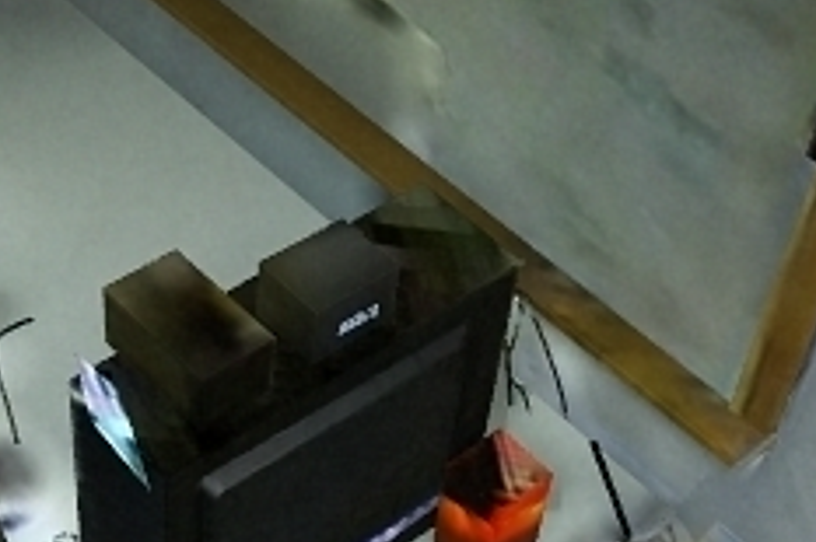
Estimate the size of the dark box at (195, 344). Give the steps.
Real span ≈ 16.7 cm
Edges: (122, 276), (255, 400)
Span in the image = √((255 - 122)² + (400 - 276)²) = 182 px
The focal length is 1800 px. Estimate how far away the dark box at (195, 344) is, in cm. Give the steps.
Depth = focal length · real span / span in the image = 1800 · 16.7 / 182 = 165.2 cm
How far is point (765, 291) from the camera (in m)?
1.879
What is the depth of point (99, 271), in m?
2.332
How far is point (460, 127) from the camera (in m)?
2.136
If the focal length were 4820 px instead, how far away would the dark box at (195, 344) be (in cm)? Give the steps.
Depth = focal length · real span / span in the image = 4820 · 16.7 / 182 = 442.3 cm
